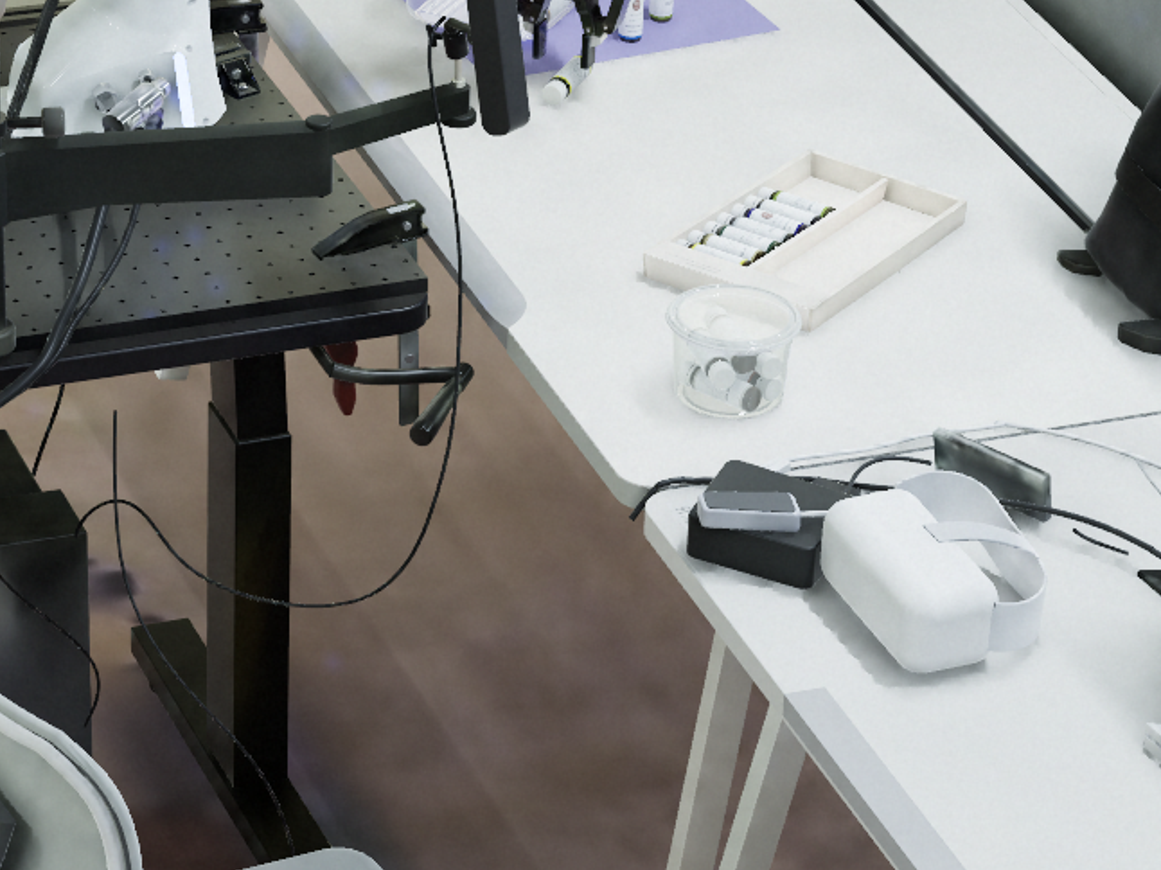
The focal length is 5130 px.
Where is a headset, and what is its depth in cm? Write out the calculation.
Position in the image: (890, 592)
Edge pixels: (847, 603), (1027, 540)
Apparent size = √((1027 - 847)² + (603 - 540)²) = 191 px
Physical size ≈ 16.2 cm
Distance from the camera = focal length × physical size / apparent size = 5130 × 16.2 / 191 = 435.1 cm
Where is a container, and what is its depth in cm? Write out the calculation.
Position in the image: (748, 376)
Edge pixels: (673, 372), (785, 381)
Apparent size = √((785 - 673)² + (381 - 372)²) = 112 px
Physical size ≈ 9.8 cm
Distance from the camera = focal length × physical size / apparent size = 5130 × 9.8 / 112 = 448.9 cm
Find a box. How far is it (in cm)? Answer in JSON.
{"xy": [849, 252], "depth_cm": 481.0}
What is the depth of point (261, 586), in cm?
508.1
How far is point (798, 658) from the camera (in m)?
4.181
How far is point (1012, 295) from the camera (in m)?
4.751
